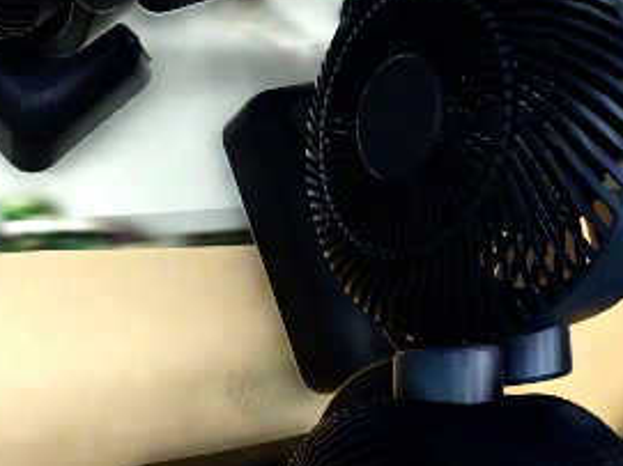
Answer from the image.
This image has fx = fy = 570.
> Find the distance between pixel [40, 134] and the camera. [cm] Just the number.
29.3
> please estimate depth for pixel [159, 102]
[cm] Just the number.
38.6
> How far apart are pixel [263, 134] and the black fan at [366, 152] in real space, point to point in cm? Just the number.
12.8
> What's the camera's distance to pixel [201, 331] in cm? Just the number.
35.9
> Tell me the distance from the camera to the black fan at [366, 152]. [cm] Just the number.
23.3
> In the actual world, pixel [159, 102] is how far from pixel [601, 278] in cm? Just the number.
31.0
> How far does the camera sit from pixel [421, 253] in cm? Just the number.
20.7
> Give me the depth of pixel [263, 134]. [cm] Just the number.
34.7
